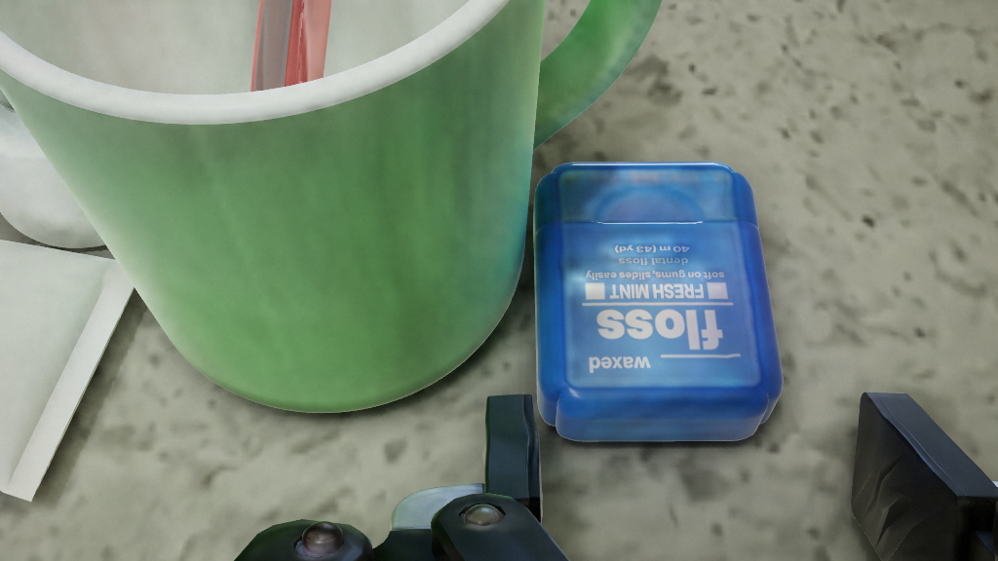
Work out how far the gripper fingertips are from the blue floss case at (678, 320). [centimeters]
2.0 centimeters
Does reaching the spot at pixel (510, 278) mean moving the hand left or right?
Left
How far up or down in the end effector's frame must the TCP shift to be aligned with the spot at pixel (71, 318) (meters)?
0.015 meters up
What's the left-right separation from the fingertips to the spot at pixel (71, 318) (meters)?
0.107 meters to the left
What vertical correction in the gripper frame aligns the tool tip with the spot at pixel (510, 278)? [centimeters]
2.3 centimeters up
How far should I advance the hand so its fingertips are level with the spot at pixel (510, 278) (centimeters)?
1.6 centimeters
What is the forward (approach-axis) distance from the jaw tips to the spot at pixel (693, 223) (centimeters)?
2.4 centimeters
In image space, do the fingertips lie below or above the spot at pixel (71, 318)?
Below
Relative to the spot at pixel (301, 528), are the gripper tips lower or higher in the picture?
Higher
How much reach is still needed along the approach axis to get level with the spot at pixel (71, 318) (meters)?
0.019 meters
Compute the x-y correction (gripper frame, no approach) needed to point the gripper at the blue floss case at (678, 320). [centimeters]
0.1 centimeters to the left / 1.8 centimeters up
